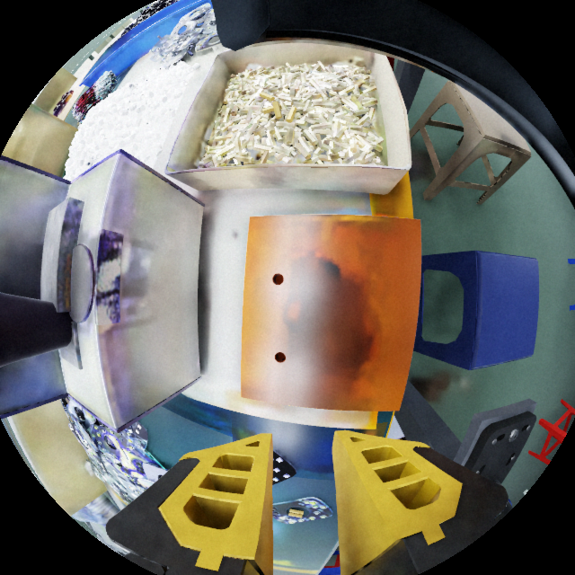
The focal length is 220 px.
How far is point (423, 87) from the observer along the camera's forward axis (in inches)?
29.74

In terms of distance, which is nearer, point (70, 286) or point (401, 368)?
point (70, 286)

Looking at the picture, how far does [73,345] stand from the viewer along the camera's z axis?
0.201 ft

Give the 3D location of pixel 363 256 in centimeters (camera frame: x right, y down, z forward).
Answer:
(4.2, -1.7, 11.4)

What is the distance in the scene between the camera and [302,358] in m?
0.119

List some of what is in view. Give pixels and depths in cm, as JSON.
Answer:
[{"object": "flat rectangular block", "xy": [350, 271], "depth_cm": 11.5}, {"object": "beige stool", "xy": [477, 145], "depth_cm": 37.8}, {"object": "blue stool", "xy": [488, 333], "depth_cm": 34.5}]

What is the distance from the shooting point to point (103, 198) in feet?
0.199

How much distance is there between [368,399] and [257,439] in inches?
3.06

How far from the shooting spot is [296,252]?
0.395 ft

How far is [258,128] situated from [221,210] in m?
0.063

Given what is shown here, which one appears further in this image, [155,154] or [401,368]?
[155,154]

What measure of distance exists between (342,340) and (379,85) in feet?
0.654

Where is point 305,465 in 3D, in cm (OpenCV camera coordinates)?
(1.4, 13.7, 12.8)

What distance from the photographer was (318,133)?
0.114 metres

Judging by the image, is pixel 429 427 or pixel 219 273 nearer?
pixel 219 273

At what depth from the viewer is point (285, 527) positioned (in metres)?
0.129

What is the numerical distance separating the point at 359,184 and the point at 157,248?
117mm

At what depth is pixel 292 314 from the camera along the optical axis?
12.1 cm
